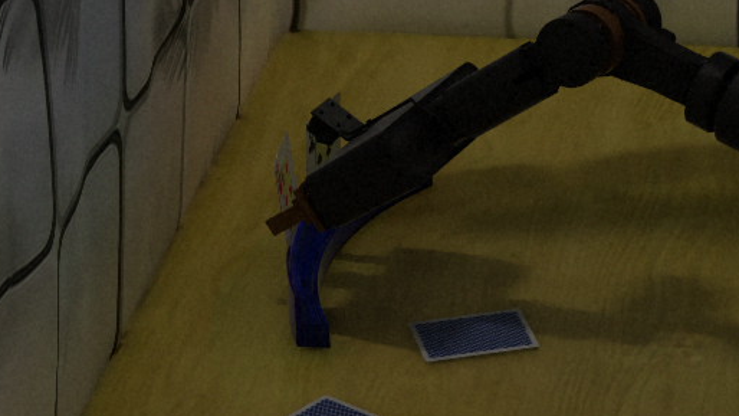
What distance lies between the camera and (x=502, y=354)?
2.484 meters

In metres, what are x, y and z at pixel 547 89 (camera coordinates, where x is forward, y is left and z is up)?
(2.400, -0.126, 0.084)

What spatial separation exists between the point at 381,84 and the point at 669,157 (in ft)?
0.943

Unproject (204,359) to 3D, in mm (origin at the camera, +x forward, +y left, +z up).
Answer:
(2497, 122, -112)

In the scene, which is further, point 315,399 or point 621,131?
point 621,131

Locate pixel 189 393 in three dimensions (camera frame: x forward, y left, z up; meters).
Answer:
(2.451, 0.131, -0.135)

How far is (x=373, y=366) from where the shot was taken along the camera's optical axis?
247.7 centimetres

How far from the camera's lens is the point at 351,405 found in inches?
95.33

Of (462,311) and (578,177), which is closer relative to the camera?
(462,311)

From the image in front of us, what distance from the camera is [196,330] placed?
253.7cm

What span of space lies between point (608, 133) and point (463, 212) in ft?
0.605

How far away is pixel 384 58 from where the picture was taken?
296.8 centimetres

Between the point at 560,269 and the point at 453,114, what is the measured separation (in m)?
0.217

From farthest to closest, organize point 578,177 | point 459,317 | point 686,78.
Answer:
point 578,177, point 459,317, point 686,78

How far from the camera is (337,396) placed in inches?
96.02

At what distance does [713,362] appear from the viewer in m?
2.462

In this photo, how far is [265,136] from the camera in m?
2.836

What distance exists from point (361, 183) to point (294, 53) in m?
0.561

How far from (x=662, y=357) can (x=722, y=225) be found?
218 millimetres

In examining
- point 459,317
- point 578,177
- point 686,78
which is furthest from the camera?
point 578,177

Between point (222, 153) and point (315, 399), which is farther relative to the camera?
point (222, 153)

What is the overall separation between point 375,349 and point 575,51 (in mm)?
285

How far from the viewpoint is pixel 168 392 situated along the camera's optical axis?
2.455 meters
